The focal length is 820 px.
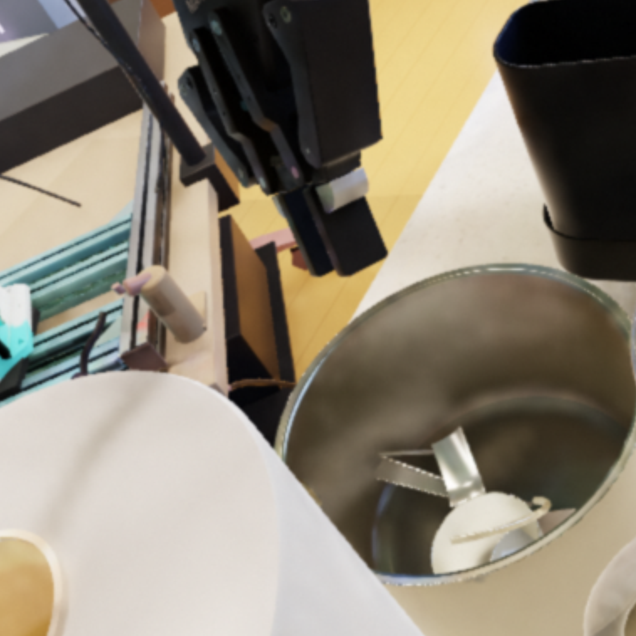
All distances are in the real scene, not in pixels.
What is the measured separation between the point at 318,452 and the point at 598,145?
7.79 inches

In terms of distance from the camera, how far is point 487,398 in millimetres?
465

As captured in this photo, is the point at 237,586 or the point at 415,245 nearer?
the point at 237,586

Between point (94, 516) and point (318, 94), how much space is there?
0.178 m

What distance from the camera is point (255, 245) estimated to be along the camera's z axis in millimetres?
2193

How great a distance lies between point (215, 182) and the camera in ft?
4.092

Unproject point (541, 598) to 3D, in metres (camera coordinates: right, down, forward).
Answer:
(0.088, 0.111, 0.312)

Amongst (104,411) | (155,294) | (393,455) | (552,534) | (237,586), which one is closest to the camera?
(237,586)

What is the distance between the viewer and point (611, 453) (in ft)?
1.340

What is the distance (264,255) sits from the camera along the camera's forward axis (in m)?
2.082

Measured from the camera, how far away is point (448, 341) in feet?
1.437

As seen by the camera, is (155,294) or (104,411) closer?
(104,411)

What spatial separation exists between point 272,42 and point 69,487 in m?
0.196

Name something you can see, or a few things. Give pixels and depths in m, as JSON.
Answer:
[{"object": "flat metal utensil", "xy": [413, 477], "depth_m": 0.419}, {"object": "rounded utensil", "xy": [475, 529], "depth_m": 0.391}]

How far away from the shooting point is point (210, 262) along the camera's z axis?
42.41 inches

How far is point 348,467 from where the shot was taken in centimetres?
43.0

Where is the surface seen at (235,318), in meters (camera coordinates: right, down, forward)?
(-0.157, 0.001, 1.636)

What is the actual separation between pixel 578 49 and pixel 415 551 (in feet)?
0.878
